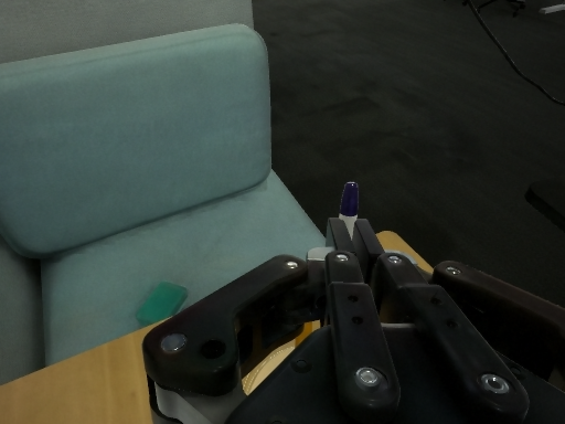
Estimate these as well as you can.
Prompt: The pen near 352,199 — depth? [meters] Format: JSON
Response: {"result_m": 0.158}

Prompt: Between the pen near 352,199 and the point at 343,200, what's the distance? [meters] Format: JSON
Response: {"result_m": 0.004}

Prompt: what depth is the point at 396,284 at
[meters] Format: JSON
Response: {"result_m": 0.111}

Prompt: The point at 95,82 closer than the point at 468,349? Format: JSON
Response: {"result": false}

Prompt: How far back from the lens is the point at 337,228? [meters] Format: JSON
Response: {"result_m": 0.155}

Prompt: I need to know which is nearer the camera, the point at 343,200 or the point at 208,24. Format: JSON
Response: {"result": "point at 343,200"}

